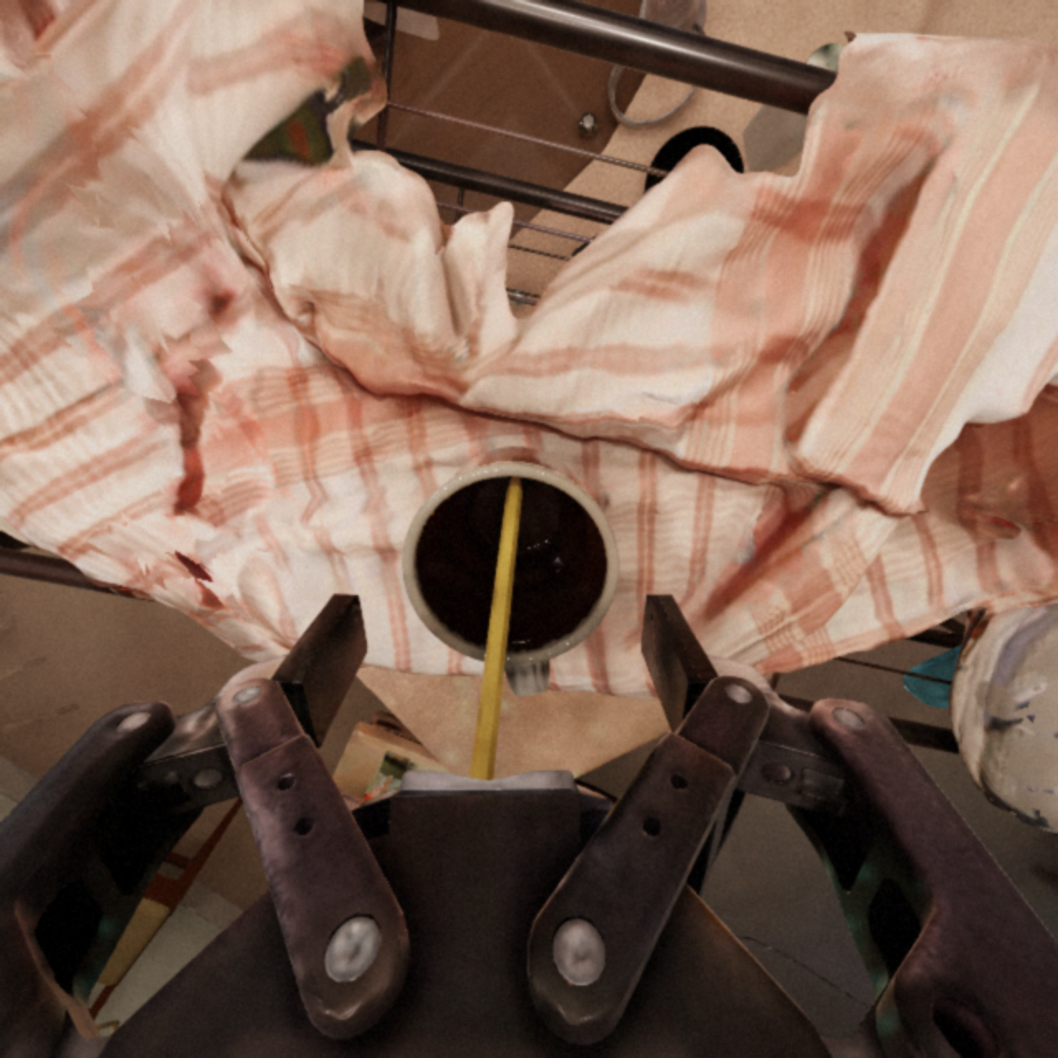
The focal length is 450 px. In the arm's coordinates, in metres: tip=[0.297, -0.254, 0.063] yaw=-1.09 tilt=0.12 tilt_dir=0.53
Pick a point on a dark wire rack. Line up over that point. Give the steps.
Dark wire rack: at (804, 80)
Spot straight below the gripper: (511, 555)
Offset right in the picture ≈ 0.117 m
Offset up in the picture ≈ 0.183 m
Picture right, in the arm's axes = (cos(yaw), sin(yaw)) = (cos(-1.09), sin(-1.09)) = (0.462, -0.887)
Picture up, in the arm's axes = (-sin(yaw), cos(yaw)) = (0.887, 0.462)
Move = offset right × picture right + offset up × picture up = 0.117 × (0.462, -0.887) + 0.183 × (0.887, 0.462) = (0.216, -0.019) m
New position = tip + move = (0.297, -0.254) + (0.216, -0.019) = (0.513, -0.273) m
Length of the move = √(0.216² + (-0.019)²) = 0.217 m
Lined up to begin with (within 0.02 m)? 0.217 ≥ 0.02, so no
